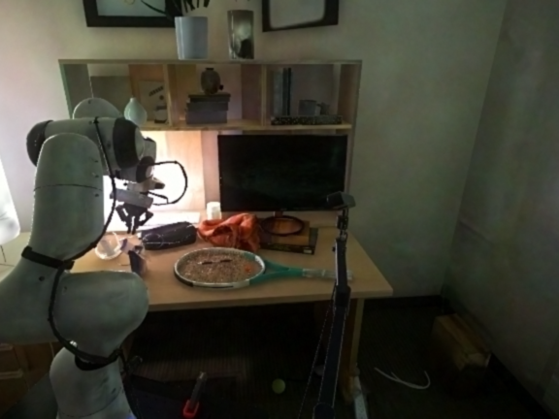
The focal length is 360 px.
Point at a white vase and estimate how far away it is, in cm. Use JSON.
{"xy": [133, 107], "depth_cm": 154.1}
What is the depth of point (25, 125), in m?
1.74
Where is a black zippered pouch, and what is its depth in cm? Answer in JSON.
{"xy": [173, 234], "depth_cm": 158.5}
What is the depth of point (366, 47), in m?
1.75
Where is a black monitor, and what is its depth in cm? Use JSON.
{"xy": [254, 185], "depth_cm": 151.1}
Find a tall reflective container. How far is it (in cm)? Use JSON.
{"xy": [244, 44], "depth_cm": 144.4}
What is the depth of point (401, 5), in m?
1.70
